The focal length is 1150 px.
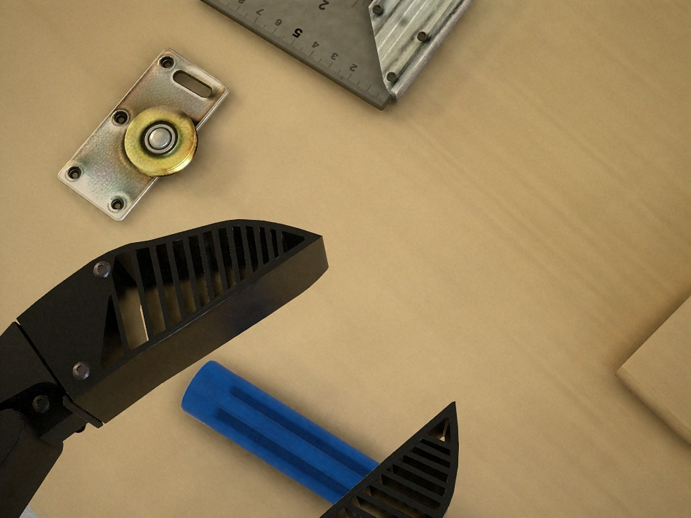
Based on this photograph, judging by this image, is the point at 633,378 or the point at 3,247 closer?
the point at 633,378

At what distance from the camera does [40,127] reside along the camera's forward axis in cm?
50.3

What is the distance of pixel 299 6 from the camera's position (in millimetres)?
508

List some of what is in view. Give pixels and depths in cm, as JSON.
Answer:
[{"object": "metal plate", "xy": [143, 147], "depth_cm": 48.8}, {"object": "clamp", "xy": [335, 462], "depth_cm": 43.0}]

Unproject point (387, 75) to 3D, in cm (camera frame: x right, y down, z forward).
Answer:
(1.8, -7.8, 48.8)

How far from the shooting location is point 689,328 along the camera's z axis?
0.445 metres

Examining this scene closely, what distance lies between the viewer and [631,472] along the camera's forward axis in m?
0.447

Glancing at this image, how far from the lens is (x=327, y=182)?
489 mm

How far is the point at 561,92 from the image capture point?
1.624 feet

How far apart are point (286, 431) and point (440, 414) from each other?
212 mm

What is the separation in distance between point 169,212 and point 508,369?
0.514ft

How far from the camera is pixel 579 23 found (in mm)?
504

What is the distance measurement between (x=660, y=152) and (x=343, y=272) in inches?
5.64

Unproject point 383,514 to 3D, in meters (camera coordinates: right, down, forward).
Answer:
(0.008, 0.052, 0.232)

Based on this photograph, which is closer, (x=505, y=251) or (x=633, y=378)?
(x=633, y=378)

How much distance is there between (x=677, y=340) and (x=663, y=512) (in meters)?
0.067

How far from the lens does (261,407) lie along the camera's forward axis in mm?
441
